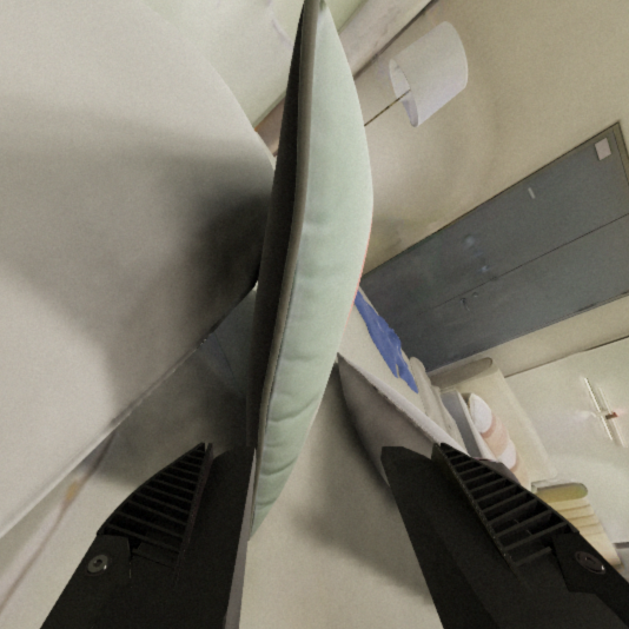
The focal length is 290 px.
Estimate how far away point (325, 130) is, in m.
0.120
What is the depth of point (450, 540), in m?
0.079
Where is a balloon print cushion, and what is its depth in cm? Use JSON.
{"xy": [287, 348], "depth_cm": 19.0}
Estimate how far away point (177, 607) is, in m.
0.062
